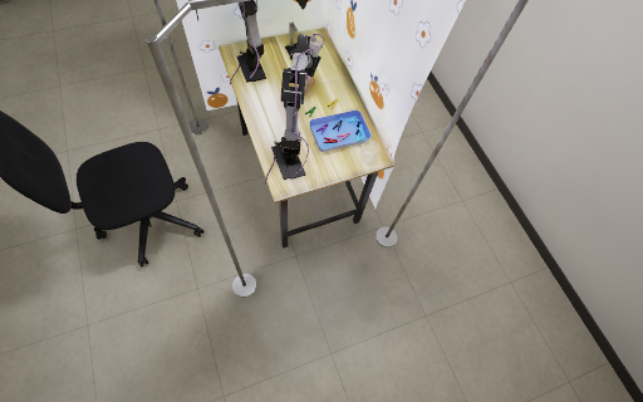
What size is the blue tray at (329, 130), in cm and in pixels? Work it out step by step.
Real span ≈ 27.0 cm
Edges: (314, 136), (366, 124)
Span in pixels = √((366 - 314)² + (136 - 124)²) = 53 px
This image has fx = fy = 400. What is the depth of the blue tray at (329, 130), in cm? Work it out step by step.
Distance = focal length × real span / span in pixels = 400 × 27.0 / 53 = 203.8 cm
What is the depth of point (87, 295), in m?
2.23
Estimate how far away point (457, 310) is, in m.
2.35
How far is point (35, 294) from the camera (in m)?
2.22
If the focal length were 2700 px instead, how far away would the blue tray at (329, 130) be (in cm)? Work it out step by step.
Distance = focal length × real span / span in pixels = 2700 × 27.0 / 53 = 1375.5 cm
